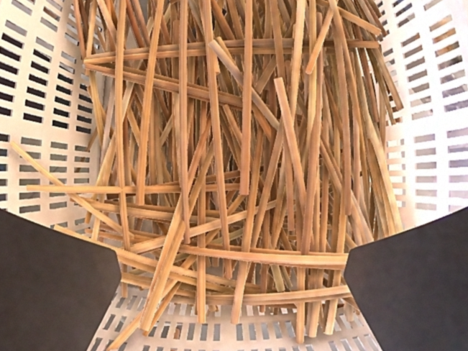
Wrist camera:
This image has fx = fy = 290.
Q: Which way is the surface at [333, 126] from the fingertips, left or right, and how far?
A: 10.0 cm right.
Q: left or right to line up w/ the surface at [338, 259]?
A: Right.
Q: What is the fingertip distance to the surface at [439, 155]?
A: 20.6 cm.
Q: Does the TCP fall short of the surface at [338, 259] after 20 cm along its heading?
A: Nope.
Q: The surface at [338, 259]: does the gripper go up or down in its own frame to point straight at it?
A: Down.
